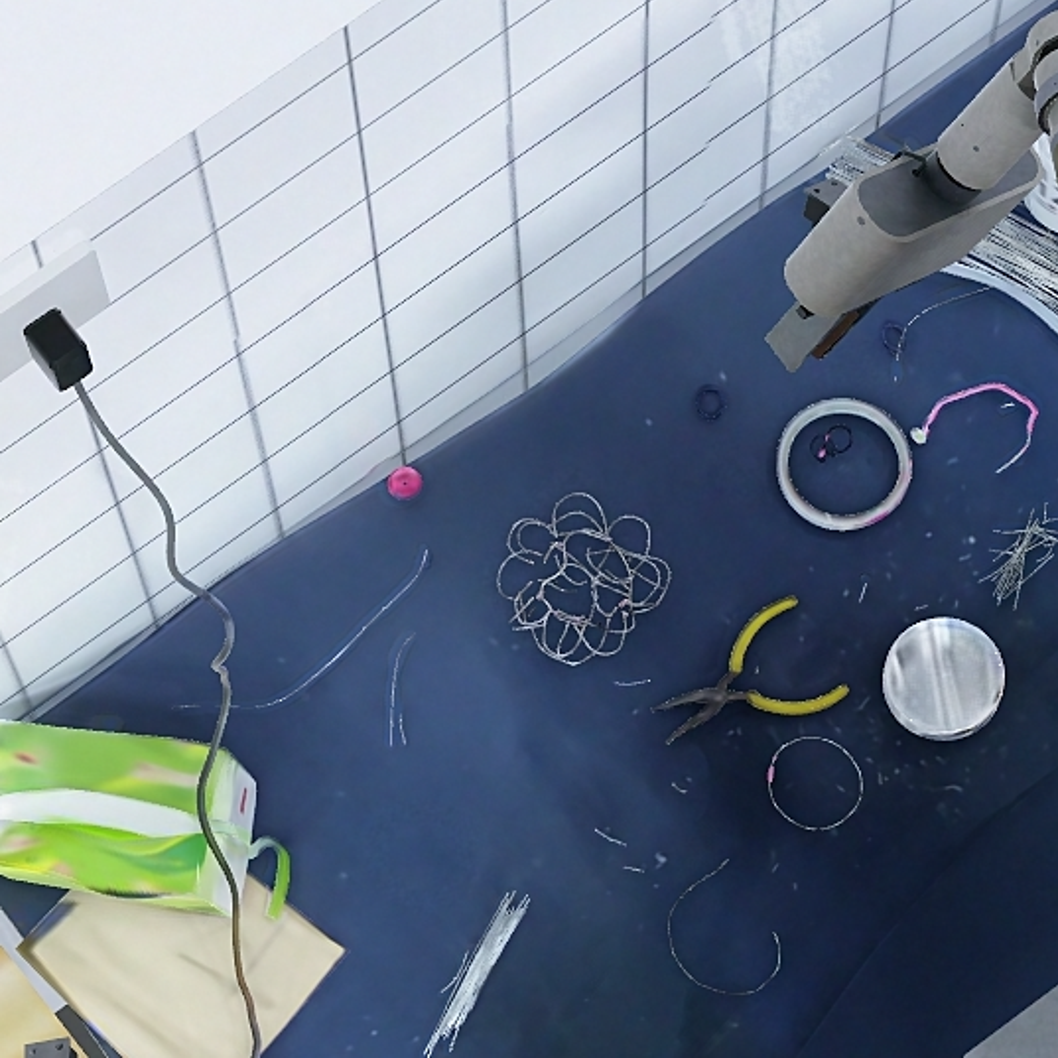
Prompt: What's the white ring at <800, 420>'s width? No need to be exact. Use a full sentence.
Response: The true width of the white ring at <800, 420> is 9 cm.

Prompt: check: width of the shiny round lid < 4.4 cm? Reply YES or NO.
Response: NO

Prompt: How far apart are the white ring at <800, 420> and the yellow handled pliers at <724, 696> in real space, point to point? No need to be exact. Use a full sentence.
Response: The distance from the white ring at <800, 420> to the yellow handled pliers at <724, 696> is 20 cm.

